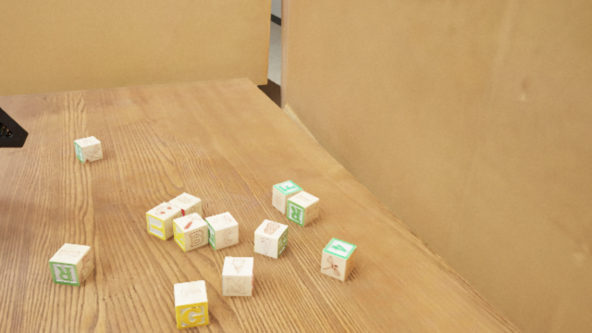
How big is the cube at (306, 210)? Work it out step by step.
Actual span: about 4.8 cm
Edges: (286, 200), (318, 216)
Span in the image = sqrt((318 - 286)^2 + (216 - 200)^2) = 36 px
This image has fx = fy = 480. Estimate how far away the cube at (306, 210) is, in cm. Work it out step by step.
Depth = focal length * actual span / span in the image = 480 * 4.8 / 36 = 64.0 cm
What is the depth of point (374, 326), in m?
0.465
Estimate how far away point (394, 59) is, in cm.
63.0
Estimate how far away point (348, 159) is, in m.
0.802
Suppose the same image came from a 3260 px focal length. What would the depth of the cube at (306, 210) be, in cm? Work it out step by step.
Depth = focal length * actual span / span in the image = 3260 * 4.8 / 36 = 434.7 cm
